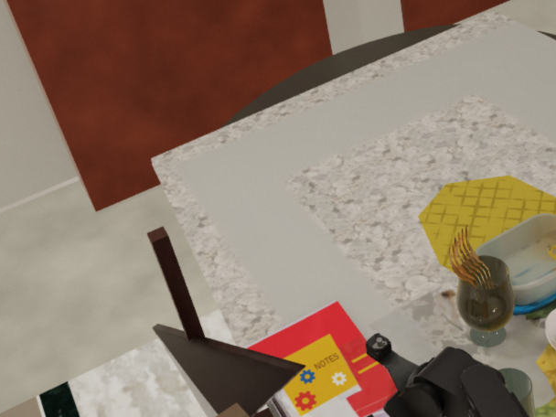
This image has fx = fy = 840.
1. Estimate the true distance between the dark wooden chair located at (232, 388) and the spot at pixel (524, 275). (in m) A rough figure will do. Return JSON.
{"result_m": 0.6}
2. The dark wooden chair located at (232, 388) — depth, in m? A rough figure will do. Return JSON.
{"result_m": 1.2}
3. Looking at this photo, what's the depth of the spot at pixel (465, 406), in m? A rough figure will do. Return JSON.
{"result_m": 1.0}
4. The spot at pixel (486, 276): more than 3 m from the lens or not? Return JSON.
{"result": false}
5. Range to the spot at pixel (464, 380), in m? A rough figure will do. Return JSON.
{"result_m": 1.0}
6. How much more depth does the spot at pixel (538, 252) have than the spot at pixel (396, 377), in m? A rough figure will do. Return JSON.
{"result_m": 0.4}
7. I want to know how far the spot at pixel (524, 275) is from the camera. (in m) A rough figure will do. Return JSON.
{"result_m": 1.5}
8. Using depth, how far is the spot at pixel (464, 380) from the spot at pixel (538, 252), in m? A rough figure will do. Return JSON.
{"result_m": 0.6}
